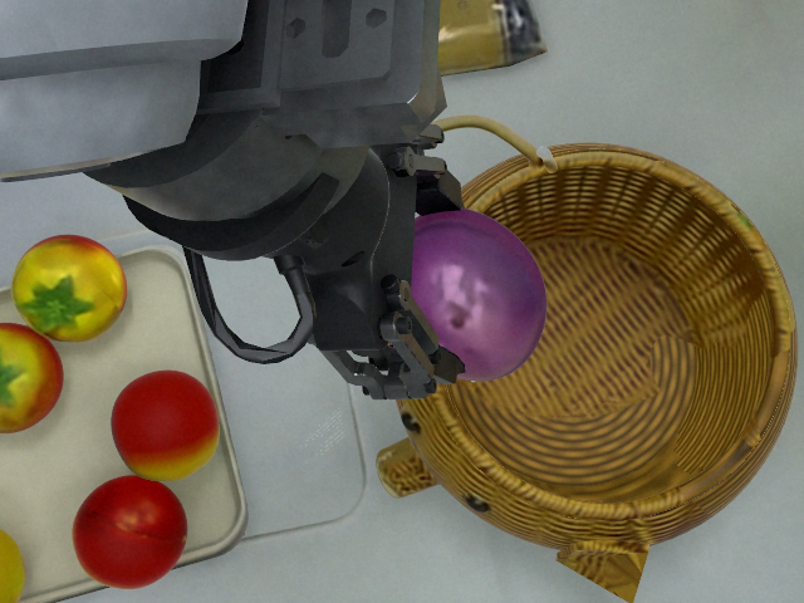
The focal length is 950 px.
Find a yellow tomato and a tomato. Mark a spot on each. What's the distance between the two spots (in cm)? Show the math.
Yellow tomato: at (49, 275), depth: about 61.2 cm
Tomato: at (136, 511), depth: about 58.7 cm
Offset in the image plane: about 15.9 cm
Depth offset = 61.2 - 58.7 = 2.5 cm
Straight-line distance = sqrt(offset in the image plane^2 + depth offset^2) = sqrt(15.9^2 + 2.5^2) = 16.1 cm
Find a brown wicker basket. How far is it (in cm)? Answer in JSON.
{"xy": [597, 479], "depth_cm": 63.3}
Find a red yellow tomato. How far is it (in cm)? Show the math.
Location: (162, 403)
Edge pixels: (147, 373), (182, 478)
Size in the image = sqrt((182 - 147)^2 + (478 - 373)^2) = 111 px
True size: about 7.1 cm
Distance from the camera = focal length * true size / size in the image = 950 * 7.1 / 111 = 60.8 cm
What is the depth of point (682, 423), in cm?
63.5
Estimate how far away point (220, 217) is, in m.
0.256
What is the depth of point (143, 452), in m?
0.589
